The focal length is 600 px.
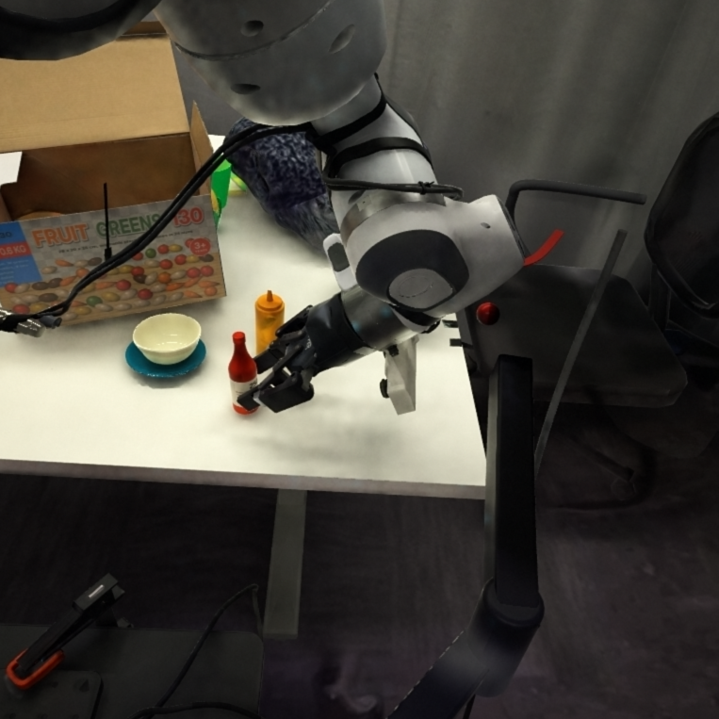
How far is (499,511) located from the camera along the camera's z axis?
29.5 cm

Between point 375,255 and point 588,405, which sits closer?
point 375,255

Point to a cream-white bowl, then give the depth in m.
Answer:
(171,330), 0.804 m

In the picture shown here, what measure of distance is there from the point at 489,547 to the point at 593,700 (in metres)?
1.23

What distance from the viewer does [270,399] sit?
640mm

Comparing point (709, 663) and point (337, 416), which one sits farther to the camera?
point (709, 663)

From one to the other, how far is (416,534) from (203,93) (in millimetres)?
1228

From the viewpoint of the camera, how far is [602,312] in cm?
151.1

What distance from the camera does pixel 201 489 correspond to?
5.100 ft

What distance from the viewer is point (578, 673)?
130.6cm

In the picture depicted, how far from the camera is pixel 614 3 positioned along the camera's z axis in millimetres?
1389

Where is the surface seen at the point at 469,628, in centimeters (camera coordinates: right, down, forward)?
(5.3, 12.8, 28.9)

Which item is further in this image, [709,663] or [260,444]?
[709,663]

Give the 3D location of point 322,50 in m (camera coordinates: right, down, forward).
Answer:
(-0.017, -0.146, 0.286)

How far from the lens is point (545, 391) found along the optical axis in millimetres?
1300

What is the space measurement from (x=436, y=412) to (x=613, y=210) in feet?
4.14

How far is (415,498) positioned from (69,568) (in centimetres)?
84.2

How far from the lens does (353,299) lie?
597 millimetres
